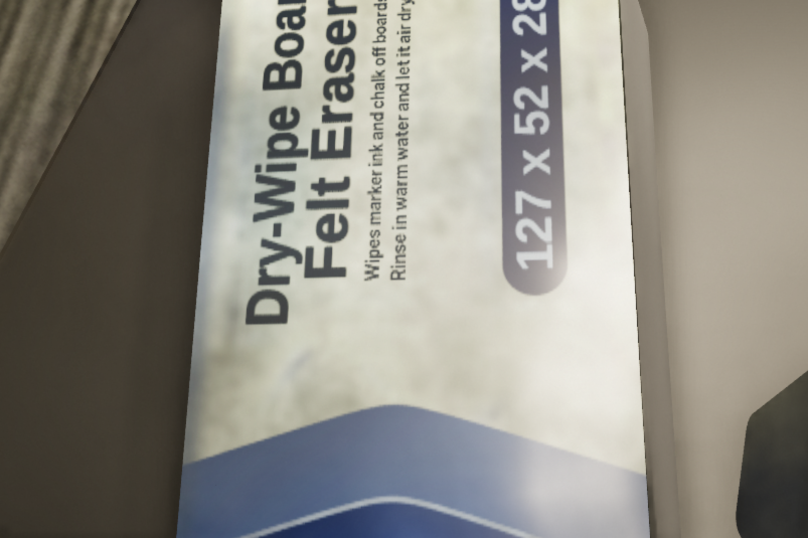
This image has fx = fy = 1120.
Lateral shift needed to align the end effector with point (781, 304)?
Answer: 55 millimeters to the right
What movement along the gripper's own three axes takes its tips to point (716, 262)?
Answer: 48 millimeters to the right, 1 millimeter up and 50 millimeters forward
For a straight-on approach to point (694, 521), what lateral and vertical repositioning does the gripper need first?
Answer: 42 millimeters to the right and 25 millimeters down
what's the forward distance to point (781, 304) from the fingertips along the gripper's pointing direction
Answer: About 45 millimeters
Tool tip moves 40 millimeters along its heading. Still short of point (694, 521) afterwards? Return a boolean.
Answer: False
